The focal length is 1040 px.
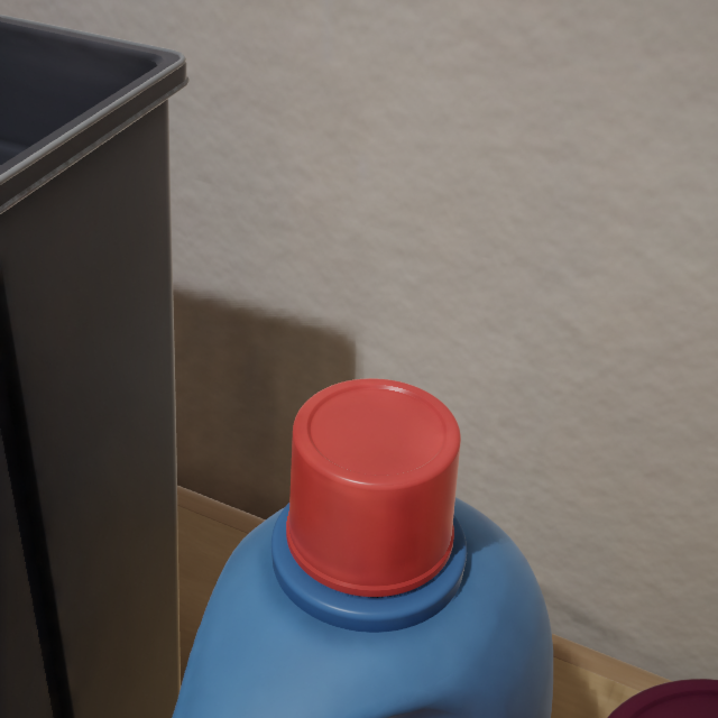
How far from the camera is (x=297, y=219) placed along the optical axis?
1.845 ft

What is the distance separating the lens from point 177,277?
625 millimetres

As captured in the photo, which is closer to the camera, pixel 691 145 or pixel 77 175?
pixel 77 175

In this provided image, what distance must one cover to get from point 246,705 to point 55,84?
23.5 cm

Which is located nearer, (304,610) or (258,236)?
(304,610)

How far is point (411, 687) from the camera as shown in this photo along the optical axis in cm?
29.8

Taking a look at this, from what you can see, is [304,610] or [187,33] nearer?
[304,610]

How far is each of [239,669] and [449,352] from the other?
0.294m

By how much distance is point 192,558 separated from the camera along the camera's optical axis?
2.143ft

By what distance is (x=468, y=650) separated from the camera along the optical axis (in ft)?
1.019

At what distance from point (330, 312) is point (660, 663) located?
28.7cm

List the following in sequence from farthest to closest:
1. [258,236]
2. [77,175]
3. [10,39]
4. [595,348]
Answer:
[258,236] → [595,348] → [10,39] → [77,175]

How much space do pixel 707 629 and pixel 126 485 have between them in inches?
13.88

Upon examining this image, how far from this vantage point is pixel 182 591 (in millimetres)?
631

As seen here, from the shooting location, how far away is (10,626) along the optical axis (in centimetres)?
36.9

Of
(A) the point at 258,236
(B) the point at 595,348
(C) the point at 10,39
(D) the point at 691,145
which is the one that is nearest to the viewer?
(C) the point at 10,39

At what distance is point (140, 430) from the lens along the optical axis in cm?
42.2

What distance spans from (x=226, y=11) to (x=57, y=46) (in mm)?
152

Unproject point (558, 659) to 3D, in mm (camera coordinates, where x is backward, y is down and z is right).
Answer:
(-603, 173, 115)

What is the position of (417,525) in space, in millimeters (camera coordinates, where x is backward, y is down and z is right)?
(-289, 46, 16)

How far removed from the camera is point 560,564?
615 millimetres

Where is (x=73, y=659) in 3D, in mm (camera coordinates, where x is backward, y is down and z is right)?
(-424, 122, -116)
